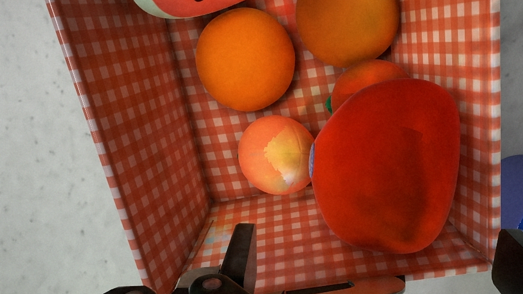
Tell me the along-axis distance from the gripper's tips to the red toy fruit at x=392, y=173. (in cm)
1.7 cm.
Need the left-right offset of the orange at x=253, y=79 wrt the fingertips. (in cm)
5.1 cm left.
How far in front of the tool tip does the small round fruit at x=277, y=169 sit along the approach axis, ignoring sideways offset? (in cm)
7.2 cm.
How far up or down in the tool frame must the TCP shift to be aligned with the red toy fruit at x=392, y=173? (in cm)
1.8 cm up.
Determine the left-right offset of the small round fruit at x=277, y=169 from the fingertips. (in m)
0.038 m left.
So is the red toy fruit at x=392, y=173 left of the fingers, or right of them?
Right.
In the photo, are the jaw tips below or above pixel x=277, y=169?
Below.
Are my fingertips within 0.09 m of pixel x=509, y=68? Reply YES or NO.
NO.
